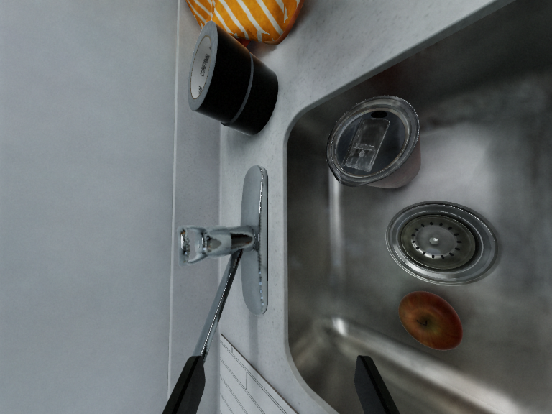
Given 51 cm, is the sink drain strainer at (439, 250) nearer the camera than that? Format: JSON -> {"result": true}
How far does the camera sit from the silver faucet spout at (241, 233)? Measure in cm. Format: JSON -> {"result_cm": 25.3}
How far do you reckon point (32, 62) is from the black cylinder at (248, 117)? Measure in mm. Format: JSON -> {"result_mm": 302}
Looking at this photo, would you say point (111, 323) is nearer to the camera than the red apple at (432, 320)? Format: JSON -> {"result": false}
